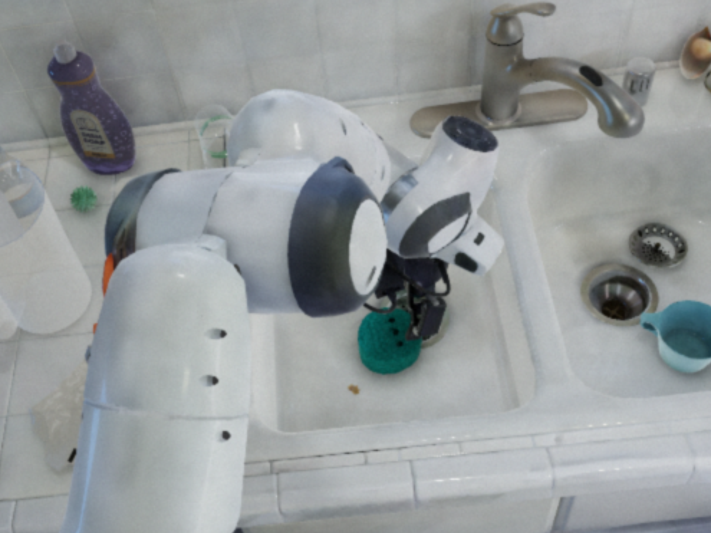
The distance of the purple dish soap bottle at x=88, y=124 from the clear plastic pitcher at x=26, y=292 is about 0.29 meters.
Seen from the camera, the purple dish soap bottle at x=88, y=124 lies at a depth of 1.26 meters.
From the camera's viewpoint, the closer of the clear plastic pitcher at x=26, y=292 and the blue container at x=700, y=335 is the clear plastic pitcher.
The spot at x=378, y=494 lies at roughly 1.03 meters from the camera.
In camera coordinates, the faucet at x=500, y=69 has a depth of 1.24 meters.
